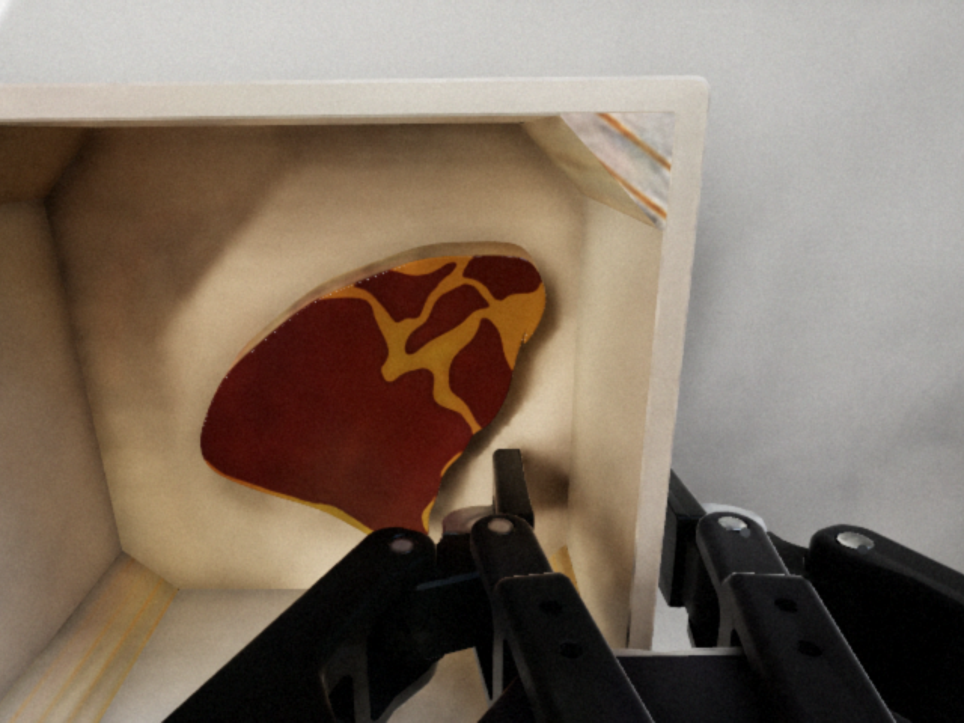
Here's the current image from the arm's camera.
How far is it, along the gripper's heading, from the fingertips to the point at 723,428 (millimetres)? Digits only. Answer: 6
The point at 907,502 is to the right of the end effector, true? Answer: yes
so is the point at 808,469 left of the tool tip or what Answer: no
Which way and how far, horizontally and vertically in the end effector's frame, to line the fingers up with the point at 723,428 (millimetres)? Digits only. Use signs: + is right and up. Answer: (41, 13)
